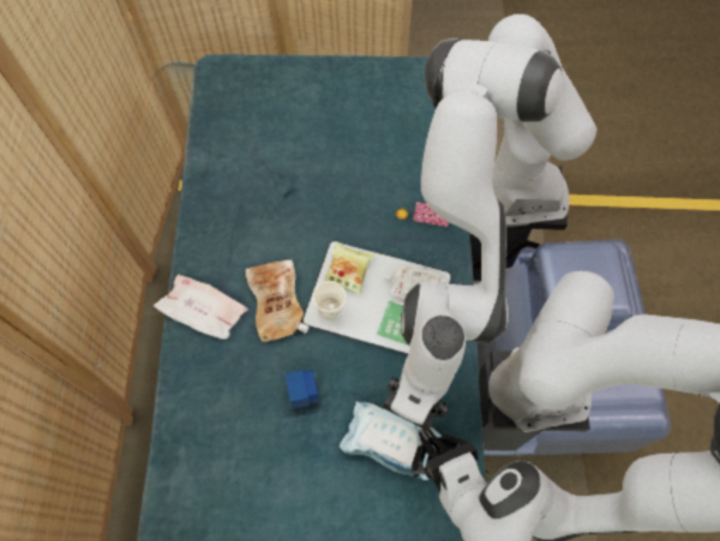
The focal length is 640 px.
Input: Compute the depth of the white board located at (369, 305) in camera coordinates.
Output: 1.5 m
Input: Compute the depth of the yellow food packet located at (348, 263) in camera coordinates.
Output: 1.5 m
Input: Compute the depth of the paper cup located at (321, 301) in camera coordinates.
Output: 1.5 m
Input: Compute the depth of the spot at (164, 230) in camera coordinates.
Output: 2.4 m
